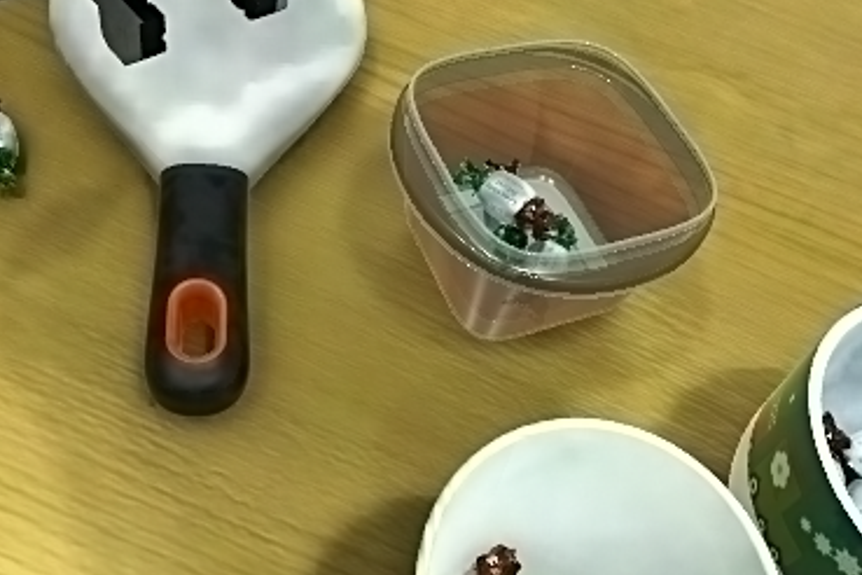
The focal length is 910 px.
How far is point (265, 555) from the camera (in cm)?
31.0
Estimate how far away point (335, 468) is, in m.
0.333
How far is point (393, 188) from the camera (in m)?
0.419
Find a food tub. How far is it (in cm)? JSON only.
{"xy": [496, 293], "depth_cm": 33.2}
